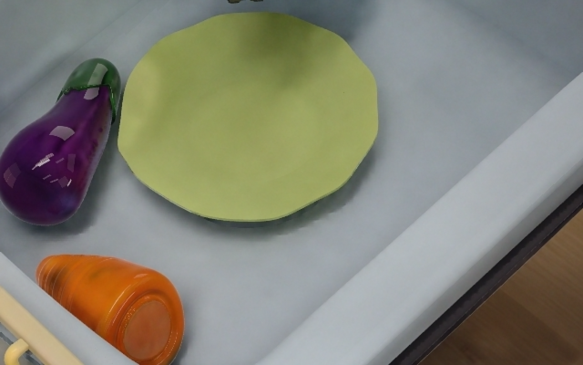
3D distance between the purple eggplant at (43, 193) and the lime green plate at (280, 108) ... 3.3 inches
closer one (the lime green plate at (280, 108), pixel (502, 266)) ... pixel (502, 266)
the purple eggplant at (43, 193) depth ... 18.4 inches
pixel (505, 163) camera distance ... 16.7 inches
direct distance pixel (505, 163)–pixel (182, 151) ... 4.6 inches
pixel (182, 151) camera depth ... 19.6 inches
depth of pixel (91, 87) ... 19.6 inches
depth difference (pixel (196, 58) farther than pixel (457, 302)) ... 4.1 inches
